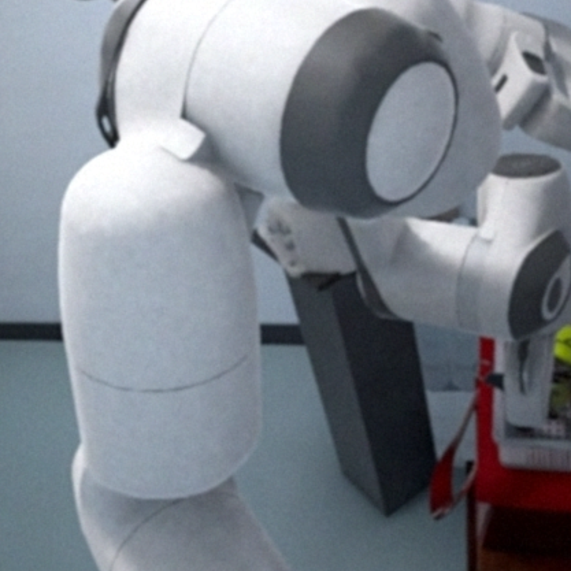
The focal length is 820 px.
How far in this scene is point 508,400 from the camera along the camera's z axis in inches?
32.97

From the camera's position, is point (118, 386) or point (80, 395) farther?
point (80, 395)

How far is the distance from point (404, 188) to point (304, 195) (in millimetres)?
47

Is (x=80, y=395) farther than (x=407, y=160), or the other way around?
(x=80, y=395)

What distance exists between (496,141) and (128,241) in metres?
0.285

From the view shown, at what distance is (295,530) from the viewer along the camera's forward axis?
1.669 m

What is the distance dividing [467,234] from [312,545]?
3.423ft

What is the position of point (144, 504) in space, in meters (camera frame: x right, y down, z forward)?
(-0.093, 0.142, 0.542)

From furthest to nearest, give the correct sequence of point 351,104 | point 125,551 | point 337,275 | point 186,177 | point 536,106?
point 337,275
point 536,106
point 125,551
point 186,177
point 351,104

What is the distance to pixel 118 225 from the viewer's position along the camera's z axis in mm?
384

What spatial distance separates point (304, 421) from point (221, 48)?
153.5 cm

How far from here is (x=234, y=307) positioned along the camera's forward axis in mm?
423

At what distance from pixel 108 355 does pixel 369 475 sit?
1255 mm

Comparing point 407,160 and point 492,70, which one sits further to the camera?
point 492,70

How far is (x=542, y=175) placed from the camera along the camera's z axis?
75.0 cm

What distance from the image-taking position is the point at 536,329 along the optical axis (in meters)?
0.740

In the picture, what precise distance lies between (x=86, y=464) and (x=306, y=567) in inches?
47.28

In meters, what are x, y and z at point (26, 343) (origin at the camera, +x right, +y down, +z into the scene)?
(-0.726, 0.161, 2.272)

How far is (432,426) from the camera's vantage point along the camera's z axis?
5.241 ft

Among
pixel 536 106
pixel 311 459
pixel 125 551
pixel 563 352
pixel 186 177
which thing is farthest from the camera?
pixel 311 459

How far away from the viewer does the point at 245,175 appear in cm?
41.8

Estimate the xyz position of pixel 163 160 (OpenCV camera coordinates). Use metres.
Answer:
(-0.060, -0.062, 0.402)

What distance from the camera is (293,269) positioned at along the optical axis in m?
1.304
